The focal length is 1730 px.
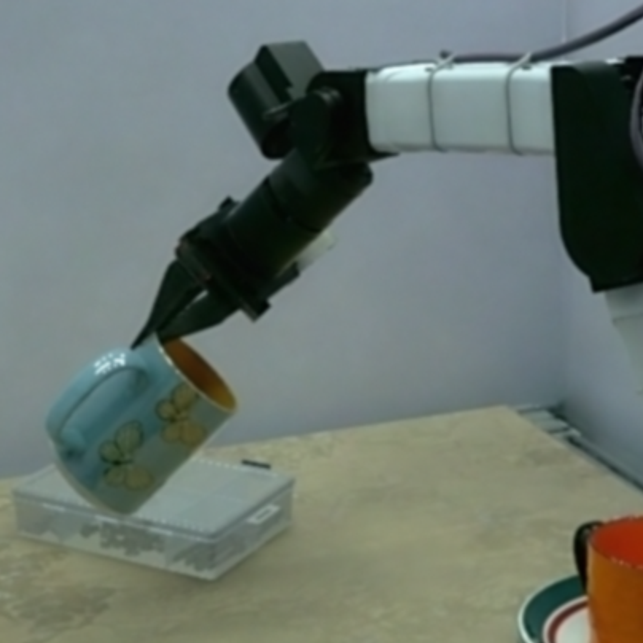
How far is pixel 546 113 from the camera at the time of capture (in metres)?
0.994

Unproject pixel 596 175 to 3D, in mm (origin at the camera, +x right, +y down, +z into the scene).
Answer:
(152, -81, 952)

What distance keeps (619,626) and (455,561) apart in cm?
26.1

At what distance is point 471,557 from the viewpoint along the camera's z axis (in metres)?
1.415

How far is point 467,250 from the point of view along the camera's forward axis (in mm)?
1736

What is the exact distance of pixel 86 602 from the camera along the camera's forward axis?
52.82 inches

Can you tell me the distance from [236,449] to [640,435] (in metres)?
0.390

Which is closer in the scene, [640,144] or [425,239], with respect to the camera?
[640,144]

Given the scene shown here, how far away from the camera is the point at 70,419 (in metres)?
1.249

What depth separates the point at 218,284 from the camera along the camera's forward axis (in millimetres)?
1218

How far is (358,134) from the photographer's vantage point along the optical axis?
3.683 feet

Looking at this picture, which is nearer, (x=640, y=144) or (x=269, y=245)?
(x=640, y=144)

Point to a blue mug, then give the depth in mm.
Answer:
(151, 420), 1218 mm

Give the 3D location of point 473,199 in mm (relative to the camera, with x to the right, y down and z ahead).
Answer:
(152, -122, 1724)

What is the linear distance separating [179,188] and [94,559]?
0.371m

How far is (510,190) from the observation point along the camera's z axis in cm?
173.6

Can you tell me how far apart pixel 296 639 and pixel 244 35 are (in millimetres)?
586
